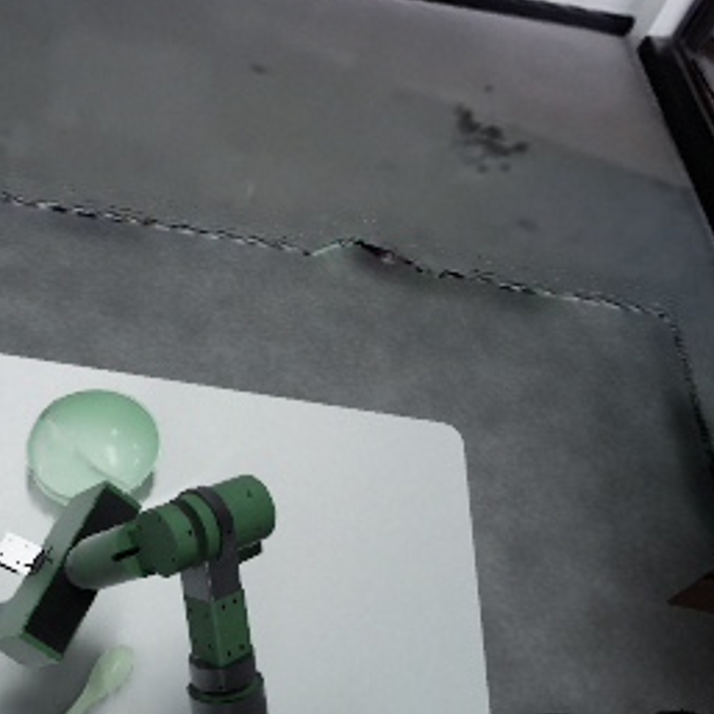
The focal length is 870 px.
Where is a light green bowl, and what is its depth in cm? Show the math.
Position in the image: (62, 462)
Opposite edges: (25, 455), (160, 431)
Size in the image = √((160 − 25)² + (455 − 431)²) = 137 px
Physical size ≈ 16.3 cm
Depth = focal length × physical size ÷ size in the image = 870 × 16.3 ÷ 137 = 103.5 cm
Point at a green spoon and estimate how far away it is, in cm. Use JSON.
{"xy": [118, 657], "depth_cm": 95.6}
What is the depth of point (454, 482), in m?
1.167
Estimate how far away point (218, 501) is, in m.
0.635
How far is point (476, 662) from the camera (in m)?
1.032
